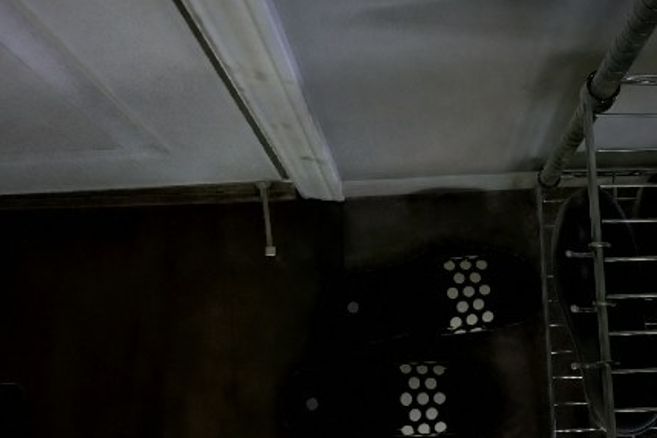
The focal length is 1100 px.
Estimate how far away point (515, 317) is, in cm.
144.7
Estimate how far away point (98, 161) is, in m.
1.301
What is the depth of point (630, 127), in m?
1.248
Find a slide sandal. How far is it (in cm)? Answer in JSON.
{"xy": [470, 277], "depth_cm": 143.1}
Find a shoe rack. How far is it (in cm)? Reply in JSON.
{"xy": [648, 17], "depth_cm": 73.4}
